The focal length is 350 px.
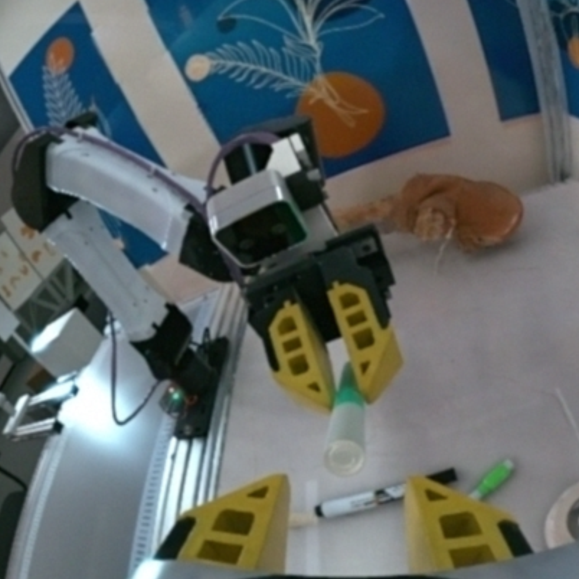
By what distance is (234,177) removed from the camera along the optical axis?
0.265 meters

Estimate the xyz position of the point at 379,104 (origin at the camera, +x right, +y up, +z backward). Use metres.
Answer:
(0.149, 0.338, -0.552)

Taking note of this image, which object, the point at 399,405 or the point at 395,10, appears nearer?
the point at 399,405

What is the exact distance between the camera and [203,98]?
57.2 centimetres

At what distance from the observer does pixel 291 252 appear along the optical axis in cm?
22.2

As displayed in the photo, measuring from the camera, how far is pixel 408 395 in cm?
36.9

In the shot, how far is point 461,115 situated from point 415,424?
550mm

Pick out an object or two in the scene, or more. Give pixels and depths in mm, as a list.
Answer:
- pen (347, 504): 289 mm

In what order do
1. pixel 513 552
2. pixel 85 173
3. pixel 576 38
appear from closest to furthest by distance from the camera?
pixel 513 552 < pixel 85 173 < pixel 576 38

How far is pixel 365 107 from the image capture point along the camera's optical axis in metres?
0.558

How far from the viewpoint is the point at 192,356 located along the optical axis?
0.516m

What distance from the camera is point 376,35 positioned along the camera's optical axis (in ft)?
1.556

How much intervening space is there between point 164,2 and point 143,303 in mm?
535

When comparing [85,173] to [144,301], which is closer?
[85,173]

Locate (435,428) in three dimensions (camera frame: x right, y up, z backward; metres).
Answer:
(0.150, -0.147, -0.320)

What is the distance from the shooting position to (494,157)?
0.575 meters

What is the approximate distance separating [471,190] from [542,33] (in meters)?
0.362

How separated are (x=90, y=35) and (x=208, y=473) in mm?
803
